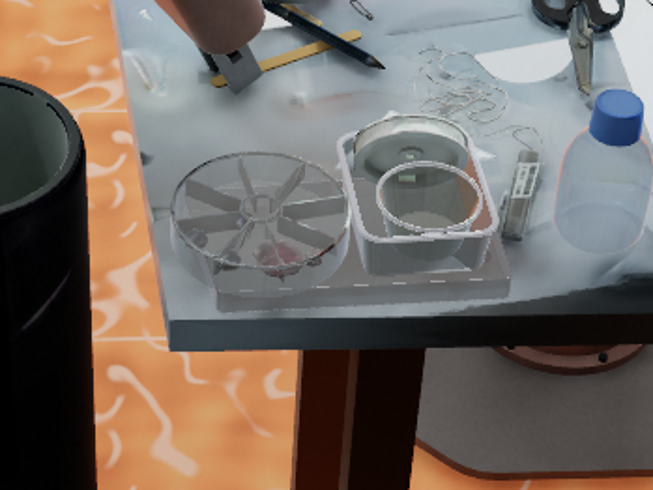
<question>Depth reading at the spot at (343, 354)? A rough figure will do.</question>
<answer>Around 1.6 metres.</answer>
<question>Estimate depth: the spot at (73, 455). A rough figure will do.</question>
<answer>Around 1.3 metres.</answer>
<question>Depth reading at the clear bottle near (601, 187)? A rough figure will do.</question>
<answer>Around 1.1 metres.</answer>
